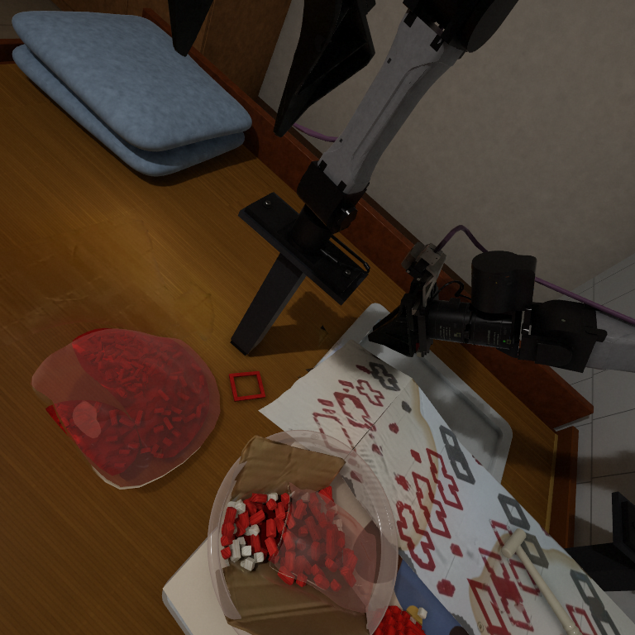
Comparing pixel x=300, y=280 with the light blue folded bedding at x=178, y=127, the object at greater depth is the light blue folded bedding at x=178, y=127.
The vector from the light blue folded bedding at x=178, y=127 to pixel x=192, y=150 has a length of 97 mm.
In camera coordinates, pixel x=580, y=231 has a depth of 1819 mm.
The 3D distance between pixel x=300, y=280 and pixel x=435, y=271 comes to 283 mm.
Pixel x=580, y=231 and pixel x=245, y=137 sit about 1555 mm from each other.
